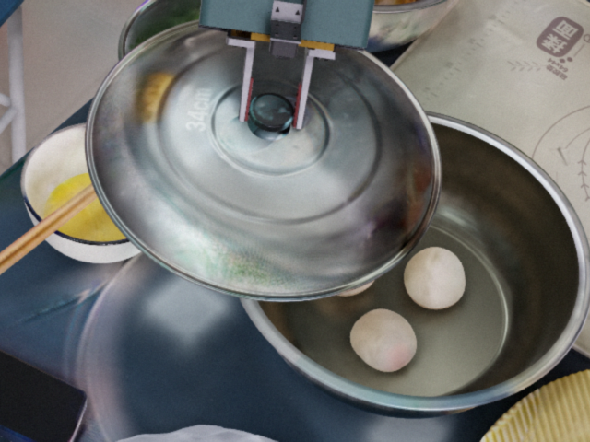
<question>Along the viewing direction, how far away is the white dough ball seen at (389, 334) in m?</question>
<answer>1.57</answer>
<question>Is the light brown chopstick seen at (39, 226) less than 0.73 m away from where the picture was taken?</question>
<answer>no</answer>
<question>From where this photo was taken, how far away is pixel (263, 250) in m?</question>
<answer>1.45</answer>
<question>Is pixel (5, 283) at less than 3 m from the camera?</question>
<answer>yes</answer>
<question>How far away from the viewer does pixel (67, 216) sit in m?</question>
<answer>1.55</answer>
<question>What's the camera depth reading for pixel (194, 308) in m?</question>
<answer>1.61</answer>
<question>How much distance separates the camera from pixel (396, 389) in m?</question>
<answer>1.58</answer>
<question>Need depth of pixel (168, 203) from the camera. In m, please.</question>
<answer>1.47</answer>
